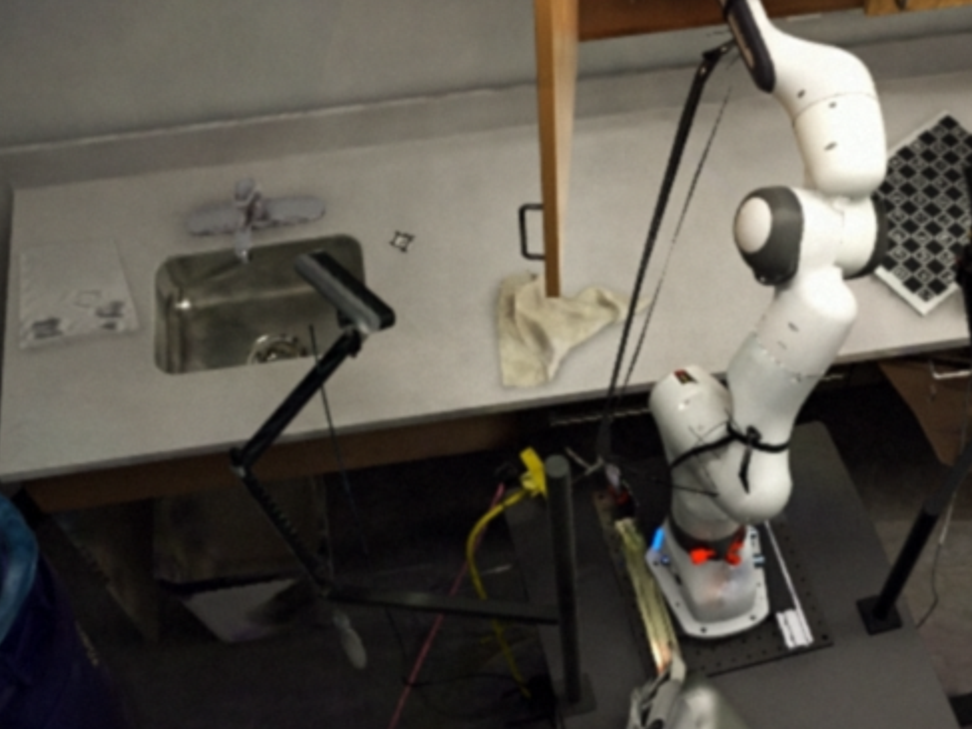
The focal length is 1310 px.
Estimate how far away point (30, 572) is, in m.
2.132
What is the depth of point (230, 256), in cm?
245.2
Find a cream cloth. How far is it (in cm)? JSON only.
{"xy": [529, 364], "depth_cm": 227.0}
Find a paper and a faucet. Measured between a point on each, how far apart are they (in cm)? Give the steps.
Paper: pixel (98, 298), depth: about 235.4 cm
Faucet: pixel (284, 206), depth: about 244.2 cm
Gap across the image: about 36.1 cm
Depth gap = 244.2 - 235.4 = 8.8 cm
Straight-line distance = sqrt(gap across the image^2 + depth gap^2) = sqrt(36.1^2 + 8.8^2) = 37.2 cm
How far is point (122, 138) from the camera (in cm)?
242.4
